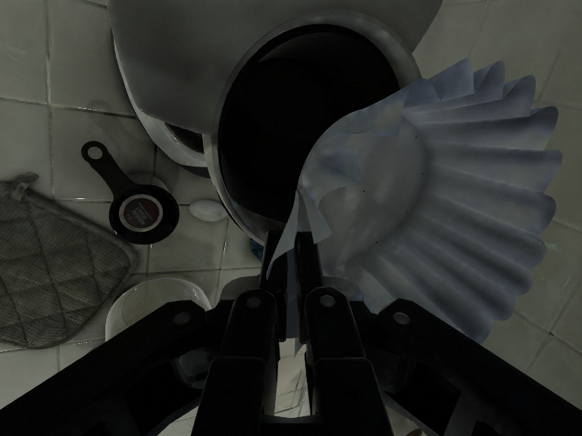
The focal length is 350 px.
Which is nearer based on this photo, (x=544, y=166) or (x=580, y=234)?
(x=544, y=166)

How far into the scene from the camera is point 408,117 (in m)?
0.172

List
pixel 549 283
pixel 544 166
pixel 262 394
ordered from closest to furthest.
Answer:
pixel 262 394, pixel 544 166, pixel 549 283

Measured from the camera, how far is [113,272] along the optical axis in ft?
1.571

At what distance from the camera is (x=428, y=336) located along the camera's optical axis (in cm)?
8.3

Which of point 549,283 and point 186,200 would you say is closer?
point 549,283

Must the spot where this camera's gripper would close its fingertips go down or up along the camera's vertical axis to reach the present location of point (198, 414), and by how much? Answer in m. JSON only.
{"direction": "down", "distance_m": 0.021}

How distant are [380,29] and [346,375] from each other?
0.593 ft

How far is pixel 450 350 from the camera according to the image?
0.259 feet

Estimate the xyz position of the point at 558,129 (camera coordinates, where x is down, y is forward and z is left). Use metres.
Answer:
(-0.094, 0.366, -0.282)

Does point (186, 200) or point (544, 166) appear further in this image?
point (186, 200)

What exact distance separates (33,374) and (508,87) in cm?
64.6

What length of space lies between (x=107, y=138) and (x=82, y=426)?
0.417 meters

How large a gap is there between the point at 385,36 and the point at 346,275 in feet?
0.437

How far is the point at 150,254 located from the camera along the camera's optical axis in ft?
1.652

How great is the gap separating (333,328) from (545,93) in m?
0.428

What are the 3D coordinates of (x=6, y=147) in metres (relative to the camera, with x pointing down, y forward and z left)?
(-0.077, 0.380, 0.311)

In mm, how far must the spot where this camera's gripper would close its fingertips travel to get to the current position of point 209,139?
77

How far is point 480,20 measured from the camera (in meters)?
0.444

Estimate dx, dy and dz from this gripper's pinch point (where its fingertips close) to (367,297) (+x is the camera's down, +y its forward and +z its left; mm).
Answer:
(28, 40, -39)

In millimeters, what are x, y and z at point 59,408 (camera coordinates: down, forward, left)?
(36, 66, 44)

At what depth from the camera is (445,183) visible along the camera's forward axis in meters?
0.192

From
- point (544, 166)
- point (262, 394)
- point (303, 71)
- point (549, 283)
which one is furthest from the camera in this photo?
point (549, 283)

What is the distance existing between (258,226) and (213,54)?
0.103 m

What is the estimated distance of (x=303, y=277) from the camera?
0.352 feet

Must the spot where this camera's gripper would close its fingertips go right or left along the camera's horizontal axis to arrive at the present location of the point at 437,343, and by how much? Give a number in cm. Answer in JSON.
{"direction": "right", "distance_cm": 3.4}

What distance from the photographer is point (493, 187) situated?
6.87 inches
